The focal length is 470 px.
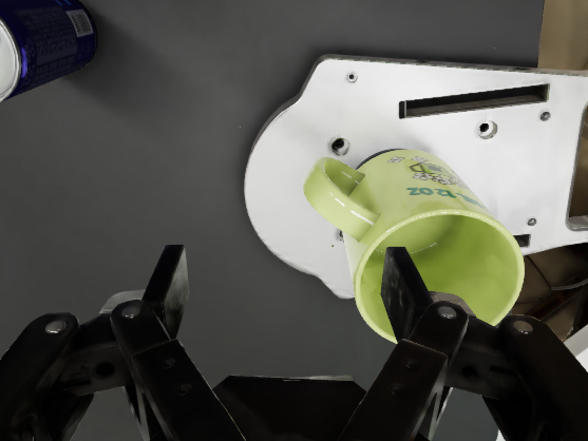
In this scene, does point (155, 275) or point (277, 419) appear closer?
point (277, 419)

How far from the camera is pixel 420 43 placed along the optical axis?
12.58 inches

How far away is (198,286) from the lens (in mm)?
406

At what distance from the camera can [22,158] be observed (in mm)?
353

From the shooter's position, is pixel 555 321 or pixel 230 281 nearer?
pixel 230 281

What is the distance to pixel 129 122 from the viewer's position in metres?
0.342

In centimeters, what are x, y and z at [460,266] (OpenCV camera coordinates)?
(10.5, 2.9, 30.3)

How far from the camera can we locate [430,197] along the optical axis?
0.783ft

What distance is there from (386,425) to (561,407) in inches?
1.62

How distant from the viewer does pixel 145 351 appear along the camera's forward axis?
0.357 ft

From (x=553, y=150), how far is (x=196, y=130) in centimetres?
25.2

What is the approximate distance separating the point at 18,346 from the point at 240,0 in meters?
0.260

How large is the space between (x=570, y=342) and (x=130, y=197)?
45.0cm

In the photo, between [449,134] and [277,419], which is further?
[449,134]

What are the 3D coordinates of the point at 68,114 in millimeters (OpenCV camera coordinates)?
(-164, -77, 338)

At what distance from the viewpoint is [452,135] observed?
327 millimetres

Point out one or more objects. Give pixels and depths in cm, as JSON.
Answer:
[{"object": "silver metal plate", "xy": [542, 157], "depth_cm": 33.5}]

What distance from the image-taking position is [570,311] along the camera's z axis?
1.365 meters
